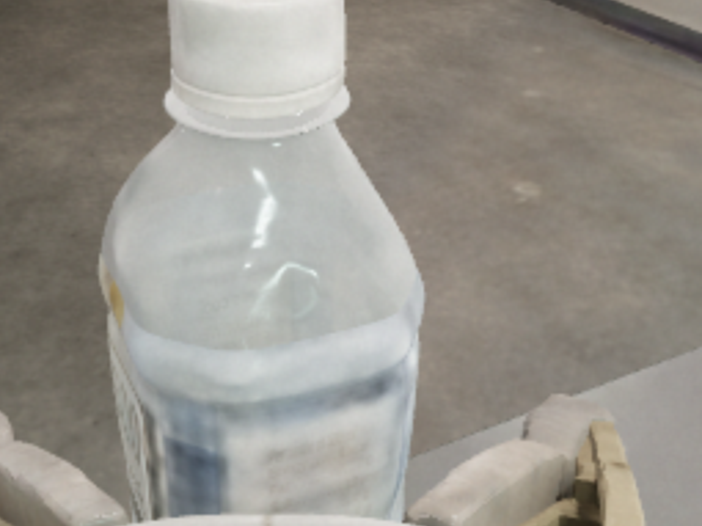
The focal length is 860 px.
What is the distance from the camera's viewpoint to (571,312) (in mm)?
1880

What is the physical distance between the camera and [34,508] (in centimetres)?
12.6

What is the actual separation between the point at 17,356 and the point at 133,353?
1.645 metres

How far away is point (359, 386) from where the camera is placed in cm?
16.0

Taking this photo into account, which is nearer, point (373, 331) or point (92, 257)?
point (373, 331)

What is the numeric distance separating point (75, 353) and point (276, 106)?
5.397 feet

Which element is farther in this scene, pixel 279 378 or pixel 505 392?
pixel 505 392

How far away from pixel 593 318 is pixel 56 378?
1105mm

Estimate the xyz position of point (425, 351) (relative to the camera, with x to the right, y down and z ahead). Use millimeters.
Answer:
(146, 175, 1746)

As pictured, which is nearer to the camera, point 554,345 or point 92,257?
point 554,345

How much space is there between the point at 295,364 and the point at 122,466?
4.558 feet

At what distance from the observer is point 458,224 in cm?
216.8

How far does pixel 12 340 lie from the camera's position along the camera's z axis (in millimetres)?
1705

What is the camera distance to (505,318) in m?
1.852

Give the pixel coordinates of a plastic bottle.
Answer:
(320, 397)

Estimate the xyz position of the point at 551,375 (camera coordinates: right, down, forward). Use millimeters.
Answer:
(383, 216, 1704)

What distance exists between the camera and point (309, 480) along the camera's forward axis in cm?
16.7

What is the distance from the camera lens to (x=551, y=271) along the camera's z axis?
6.596ft
